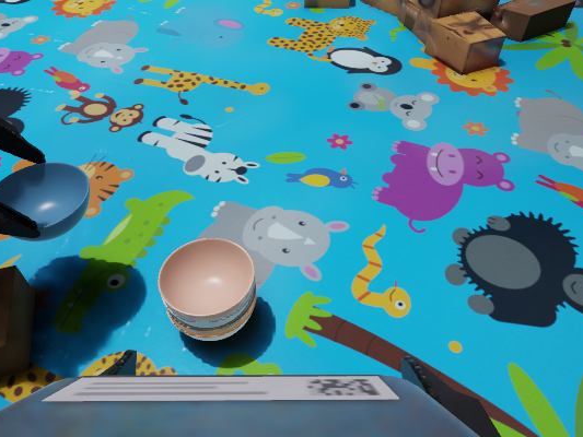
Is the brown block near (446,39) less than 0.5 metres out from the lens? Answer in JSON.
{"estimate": false}
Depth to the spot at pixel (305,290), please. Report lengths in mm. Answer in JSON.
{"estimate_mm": 454}
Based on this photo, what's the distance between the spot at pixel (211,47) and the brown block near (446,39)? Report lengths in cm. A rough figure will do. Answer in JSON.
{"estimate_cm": 38}
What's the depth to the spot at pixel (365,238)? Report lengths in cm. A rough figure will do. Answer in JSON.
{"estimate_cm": 50}
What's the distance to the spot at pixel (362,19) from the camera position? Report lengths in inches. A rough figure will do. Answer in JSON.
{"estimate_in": 34}
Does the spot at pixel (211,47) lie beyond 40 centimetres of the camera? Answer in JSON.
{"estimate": true}
